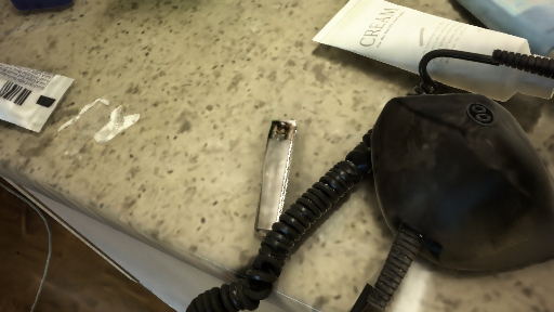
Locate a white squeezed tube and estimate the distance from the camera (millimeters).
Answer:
(30, 107), 241 millimeters

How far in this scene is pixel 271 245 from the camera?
0.18 meters

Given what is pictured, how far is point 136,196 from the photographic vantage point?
0.691 ft

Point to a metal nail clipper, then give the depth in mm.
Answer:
(268, 190), 195 mm

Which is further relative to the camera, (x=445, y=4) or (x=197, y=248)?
(x=445, y=4)

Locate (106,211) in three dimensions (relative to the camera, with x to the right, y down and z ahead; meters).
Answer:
(-0.079, 0.026, 0.209)

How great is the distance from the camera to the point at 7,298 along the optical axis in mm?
1095

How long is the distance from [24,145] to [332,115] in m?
0.16

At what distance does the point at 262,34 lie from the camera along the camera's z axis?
10.17 inches

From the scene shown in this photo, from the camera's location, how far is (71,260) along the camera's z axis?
112.9 cm

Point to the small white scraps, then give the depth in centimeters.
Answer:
(104, 125), 23.4 centimeters

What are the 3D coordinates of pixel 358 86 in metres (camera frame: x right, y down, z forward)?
(0.042, -0.035, 0.231)

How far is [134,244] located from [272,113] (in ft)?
0.93

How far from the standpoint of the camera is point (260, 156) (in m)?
0.21

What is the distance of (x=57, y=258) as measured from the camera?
1136 millimetres

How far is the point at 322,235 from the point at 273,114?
6.9cm

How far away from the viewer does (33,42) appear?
276 millimetres

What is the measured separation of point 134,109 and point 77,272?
1.01m

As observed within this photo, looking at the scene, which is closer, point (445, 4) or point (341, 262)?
point (341, 262)

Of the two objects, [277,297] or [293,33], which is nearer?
[277,297]
